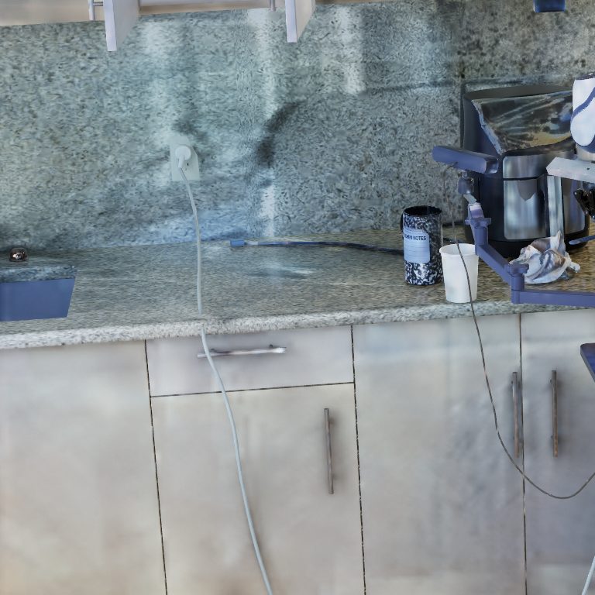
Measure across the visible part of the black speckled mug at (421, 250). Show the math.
Physical size ≈ 17.8 cm
Edge pixels: (420, 206), (423, 285)
Size in the image = sqrt((423 - 420)^2 + (285 - 206)^2) = 79 px
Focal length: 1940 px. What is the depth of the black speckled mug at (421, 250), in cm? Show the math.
Distance = focal length * physical size / size in the image = 1940 * 17.8 / 79 = 437.1 cm
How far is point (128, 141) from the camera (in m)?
4.53
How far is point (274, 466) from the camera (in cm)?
418.9
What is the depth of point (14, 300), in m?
4.49
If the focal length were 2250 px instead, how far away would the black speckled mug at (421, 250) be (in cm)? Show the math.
Distance = focal length * physical size / size in the image = 2250 * 17.8 / 79 = 507.0 cm
